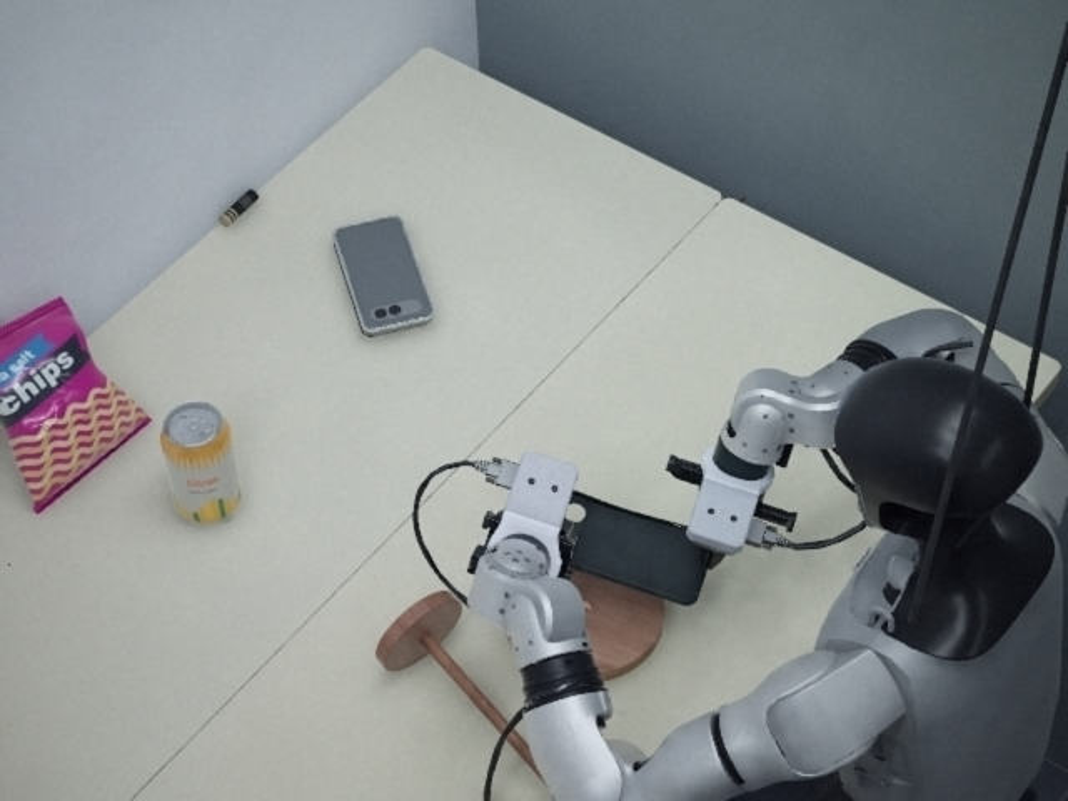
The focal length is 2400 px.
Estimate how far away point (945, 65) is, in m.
2.32
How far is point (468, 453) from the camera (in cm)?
229.2
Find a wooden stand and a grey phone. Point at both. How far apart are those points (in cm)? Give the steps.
Wooden stand: pixel (411, 643), depth ~ 209.2 cm
Grey phone: pixel (376, 299), depth ~ 239.7 cm
Difference across the image ~ 31.7 cm
Depth difference = 239.7 - 209.2 = 30.5 cm
Straight-line distance = sqrt(difference across the image**2 + depth difference**2) = sqrt(31.7**2 + 30.5**2) = 44.0 cm
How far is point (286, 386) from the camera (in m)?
2.35
